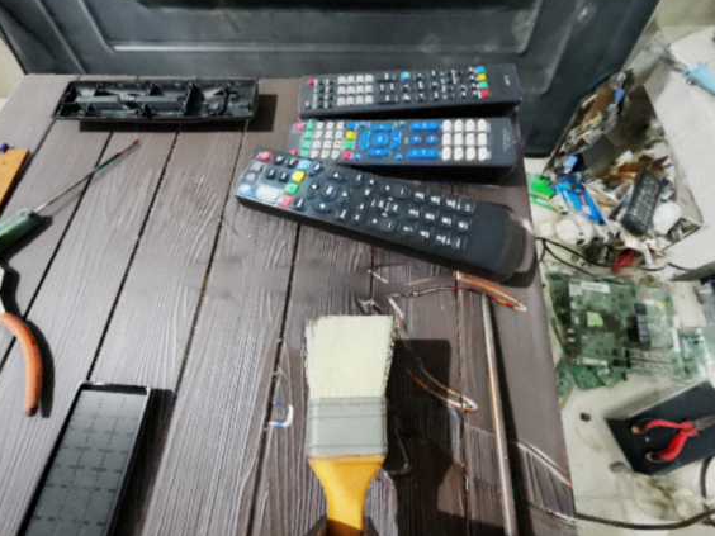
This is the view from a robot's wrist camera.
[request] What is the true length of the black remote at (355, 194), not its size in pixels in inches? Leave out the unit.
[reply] 7.7
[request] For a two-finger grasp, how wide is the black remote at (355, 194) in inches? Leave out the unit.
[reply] 1.9
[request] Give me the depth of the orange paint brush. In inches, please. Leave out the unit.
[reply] 5.1
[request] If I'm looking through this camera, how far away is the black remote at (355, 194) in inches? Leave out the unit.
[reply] 8.0
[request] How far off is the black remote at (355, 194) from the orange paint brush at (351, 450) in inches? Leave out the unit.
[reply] 6.0
